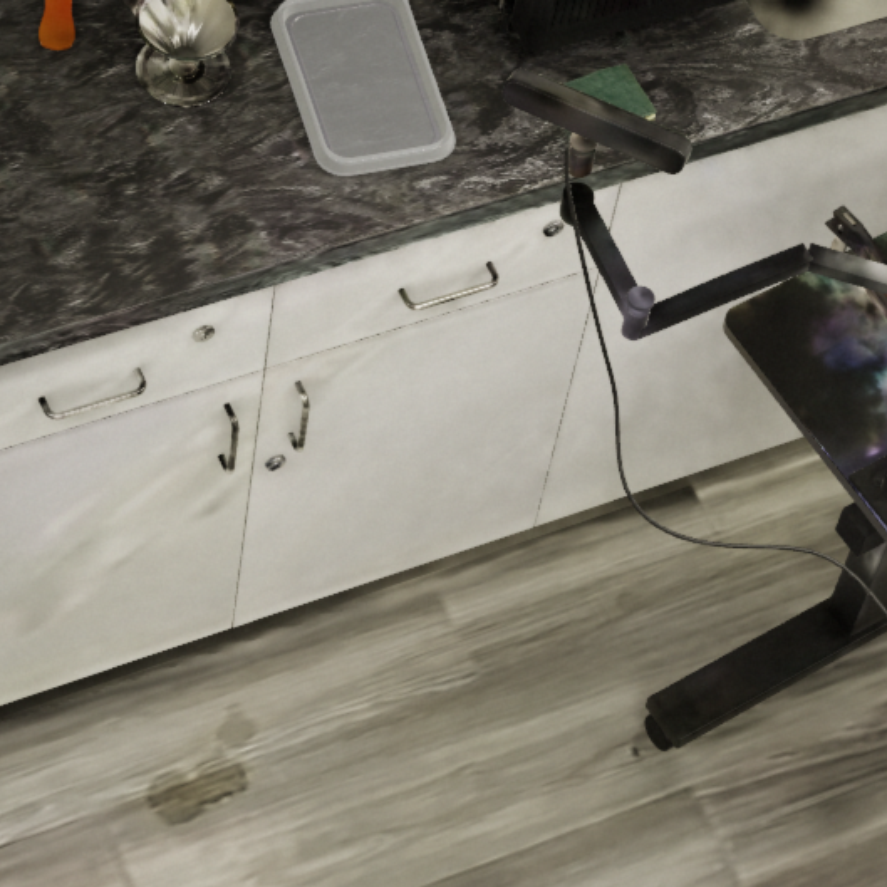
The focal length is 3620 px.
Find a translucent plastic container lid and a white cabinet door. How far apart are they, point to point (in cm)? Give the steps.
Translucent plastic container lid: at (394, 121), depth ≈ 378.3 cm
White cabinet door: at (364, 465), depth ≈ 411.9 cm
Gap in the image plane ≈ 36.5 cm
Depth gap = 411.9 - 378.3 = 33.6 cm
Total distance = sqrt(gap in the image plane^2 + depth gap^2) = sqrt(36.5^2 + 33.6^2) = 49.6 cm
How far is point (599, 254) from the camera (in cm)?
333.1
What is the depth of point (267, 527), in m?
4.134
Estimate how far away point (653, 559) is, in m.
4.586
